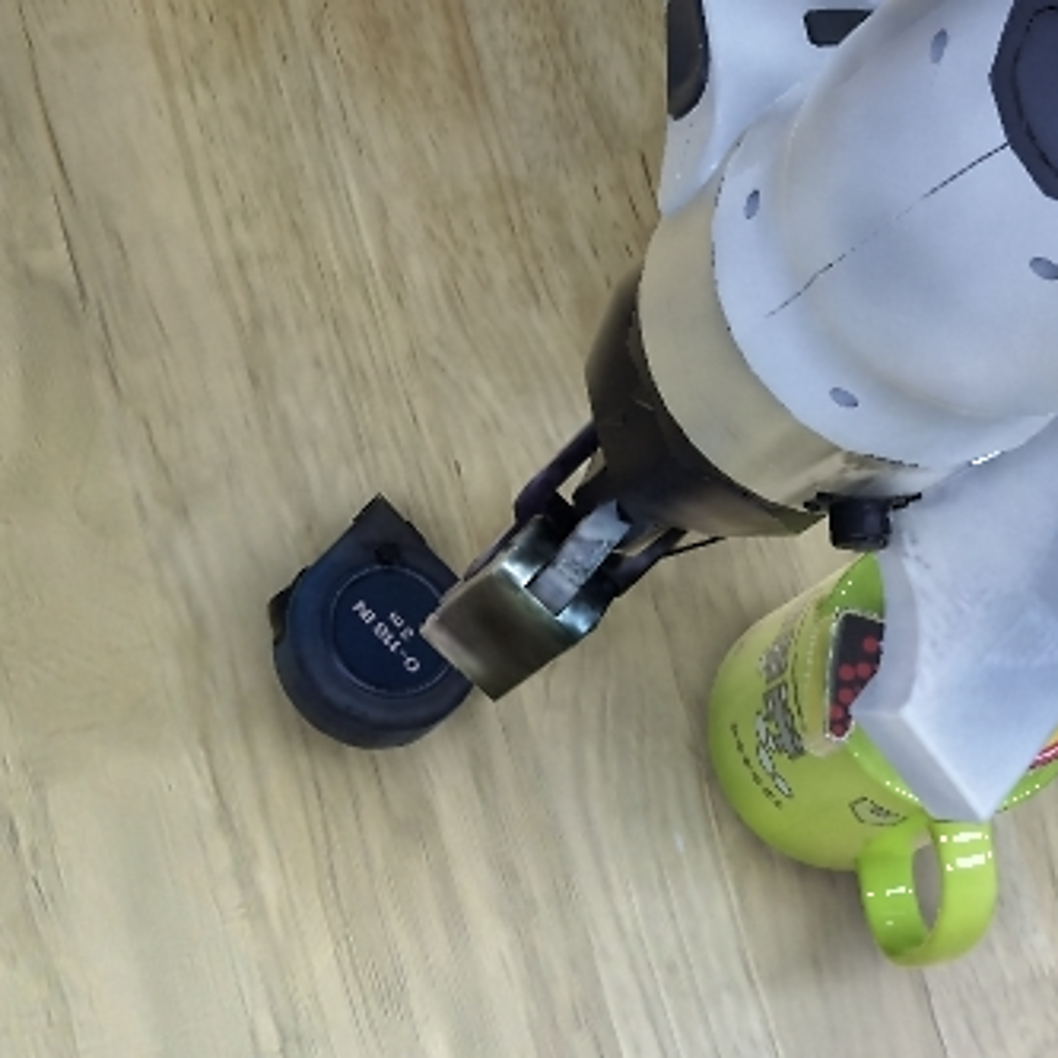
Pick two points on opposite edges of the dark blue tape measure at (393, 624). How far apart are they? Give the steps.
Physical span ≈ 6.2 cm
Endpoints: (301, 714), (451, 569)
Apparent span = sqrt((451 - 301)^2 + (714 - 569)^2) = 209 px
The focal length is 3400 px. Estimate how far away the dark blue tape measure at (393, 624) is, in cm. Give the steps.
Distance = focal length * physical span / apparent span = 3400 * 6.2 / 209 = 100.9 cm
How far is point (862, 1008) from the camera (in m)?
1.048
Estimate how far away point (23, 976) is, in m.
0.990
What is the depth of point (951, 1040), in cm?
105.3
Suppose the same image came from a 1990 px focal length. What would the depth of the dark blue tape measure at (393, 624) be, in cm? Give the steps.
Distance = focal length * physical span / apparent span = 1990 * 6.2 / 209 = 59.0 cm
